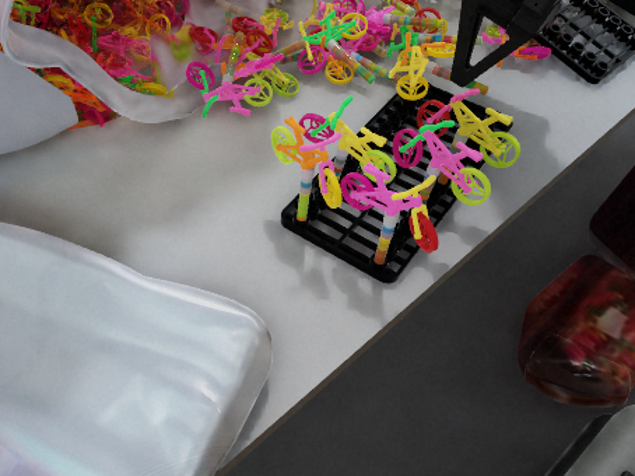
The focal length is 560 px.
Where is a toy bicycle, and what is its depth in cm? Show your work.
Position in the image: (416, 49)
Edges: (396, 63), (450, 77)
Apparent size = √((450 - 396)² + (77 - 63)²) = 56 px
Real size ≈ 5.1 cm
Depth = focal length · real size / apparent size = 560 · 5.1 / 56 = 51.0 cm
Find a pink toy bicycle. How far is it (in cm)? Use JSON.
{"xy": [252, 91], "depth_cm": 51.3}
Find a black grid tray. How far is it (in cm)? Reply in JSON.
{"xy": [551, 31], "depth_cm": 55.5}
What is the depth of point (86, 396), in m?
0.33
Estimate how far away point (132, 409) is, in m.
0.33
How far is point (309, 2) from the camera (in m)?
0.63
